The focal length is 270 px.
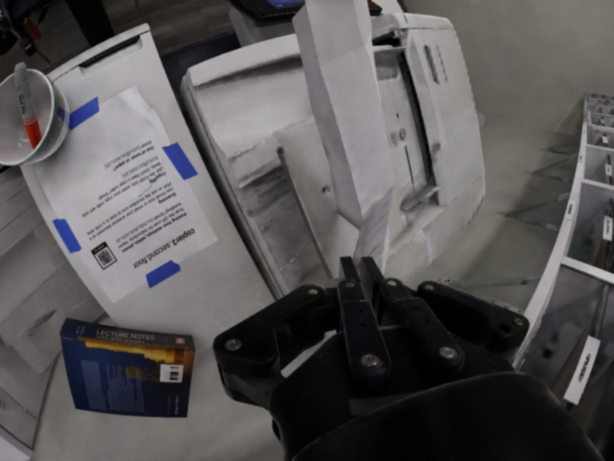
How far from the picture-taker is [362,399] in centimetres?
6.2

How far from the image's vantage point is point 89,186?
0.961ft

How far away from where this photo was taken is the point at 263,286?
1.575 ft

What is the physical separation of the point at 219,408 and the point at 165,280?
37.3cm

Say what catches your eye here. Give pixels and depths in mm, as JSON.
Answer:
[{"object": "marker", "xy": [29, 118], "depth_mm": 181}, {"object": "dark blue book", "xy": [133, 363], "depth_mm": 338}, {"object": "white paper sheet", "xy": [144, 222], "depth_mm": 350}]

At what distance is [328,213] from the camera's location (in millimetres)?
343

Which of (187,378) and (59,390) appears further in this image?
(59,390)

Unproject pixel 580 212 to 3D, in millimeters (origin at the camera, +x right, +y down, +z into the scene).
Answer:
(495, -33, 294)

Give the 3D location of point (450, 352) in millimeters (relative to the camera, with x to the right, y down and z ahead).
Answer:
(45, 38, 68)

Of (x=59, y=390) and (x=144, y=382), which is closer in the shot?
(x=144, y=382)

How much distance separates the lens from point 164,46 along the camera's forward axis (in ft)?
3.25

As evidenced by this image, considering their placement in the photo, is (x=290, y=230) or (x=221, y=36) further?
(x=221, y=36)

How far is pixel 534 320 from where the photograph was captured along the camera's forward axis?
0.543 ft

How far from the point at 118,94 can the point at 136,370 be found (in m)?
0.44

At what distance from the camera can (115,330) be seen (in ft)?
1.12

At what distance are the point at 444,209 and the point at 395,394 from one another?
0.49 meters

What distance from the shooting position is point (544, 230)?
0.60m

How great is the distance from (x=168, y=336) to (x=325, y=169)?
0.38 m
